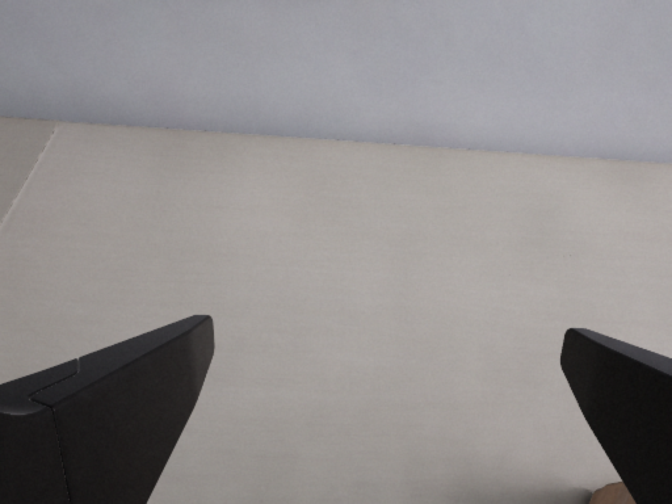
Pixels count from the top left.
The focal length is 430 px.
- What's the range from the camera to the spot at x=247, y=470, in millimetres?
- 346 millimetres.
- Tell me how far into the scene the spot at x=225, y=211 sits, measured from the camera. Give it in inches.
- 19.1 inches.
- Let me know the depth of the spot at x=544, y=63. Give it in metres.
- 0.458 metres.
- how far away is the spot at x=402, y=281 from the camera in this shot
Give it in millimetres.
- 449 millimetres.
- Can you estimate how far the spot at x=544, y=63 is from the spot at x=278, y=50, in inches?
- 11.1 inches.
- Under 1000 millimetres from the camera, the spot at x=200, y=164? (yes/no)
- Yes.
